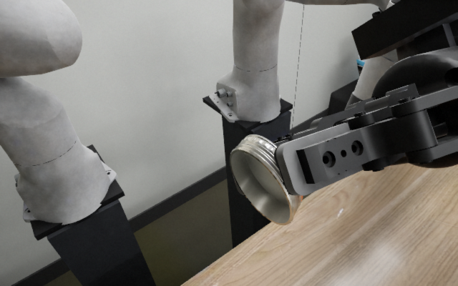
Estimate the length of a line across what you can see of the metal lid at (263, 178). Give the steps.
True size ≈ 4.3 cm
Edges: (243, 138), (287, 224)
Size in pixels = √((287 - 243)² + (224 - 138)²) = 97 px
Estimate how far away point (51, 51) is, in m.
0.39
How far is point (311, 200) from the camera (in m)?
0.59
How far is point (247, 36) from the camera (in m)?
0.66
